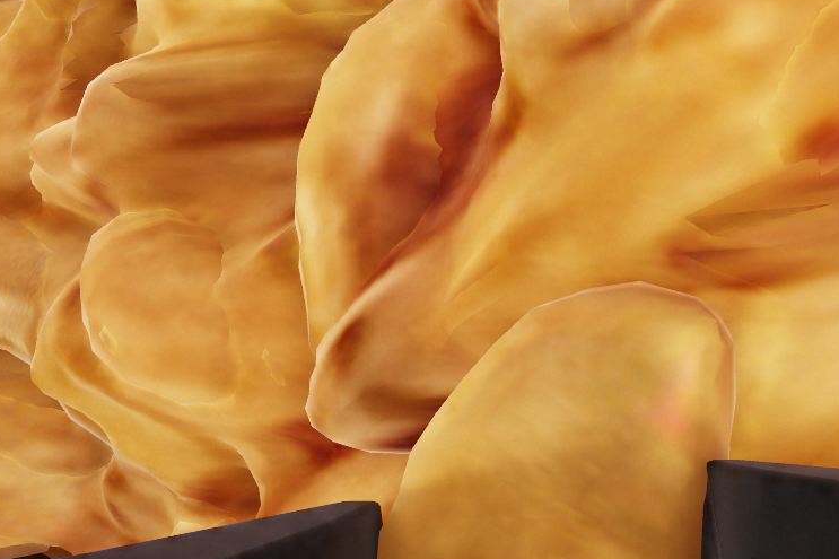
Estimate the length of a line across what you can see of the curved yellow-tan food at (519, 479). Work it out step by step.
Actual size ~ 1.9 cm
Endpoints: (404, 471), (705, 493)
Size in the image = sqrt((705 - 404)**2 + (493 - 471)**2) = 302 px
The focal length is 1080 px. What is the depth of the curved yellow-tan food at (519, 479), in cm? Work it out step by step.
Distance = focal length * actual size / size in the image = 1080 * 1.9 / 302 = 6.8 cm
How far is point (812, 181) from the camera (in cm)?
9.7
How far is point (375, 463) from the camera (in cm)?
12.9
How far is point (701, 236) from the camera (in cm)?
9.3
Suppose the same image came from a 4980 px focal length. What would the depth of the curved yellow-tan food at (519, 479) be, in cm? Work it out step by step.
Distance = focal length * actual size / size in the image = 4980 * 1.9 / 302 = 31.3 cm
